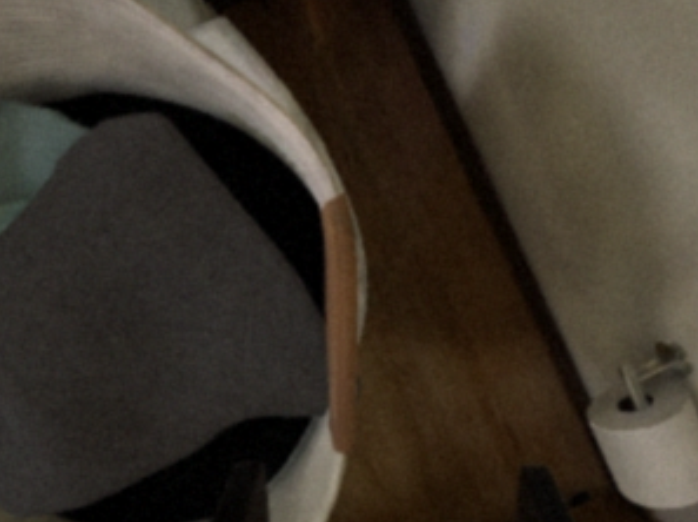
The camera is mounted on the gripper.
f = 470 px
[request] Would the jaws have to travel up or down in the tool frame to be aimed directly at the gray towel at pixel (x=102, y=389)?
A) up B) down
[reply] B
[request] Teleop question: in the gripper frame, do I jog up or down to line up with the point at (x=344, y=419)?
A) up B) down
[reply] B
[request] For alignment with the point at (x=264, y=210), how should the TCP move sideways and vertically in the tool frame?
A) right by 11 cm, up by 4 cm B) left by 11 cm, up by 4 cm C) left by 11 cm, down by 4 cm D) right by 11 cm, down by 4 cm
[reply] B
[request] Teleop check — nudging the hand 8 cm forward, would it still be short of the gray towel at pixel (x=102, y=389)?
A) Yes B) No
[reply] A
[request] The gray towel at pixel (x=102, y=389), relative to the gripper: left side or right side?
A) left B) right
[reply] A
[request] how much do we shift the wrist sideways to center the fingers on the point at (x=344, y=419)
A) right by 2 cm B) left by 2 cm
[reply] B
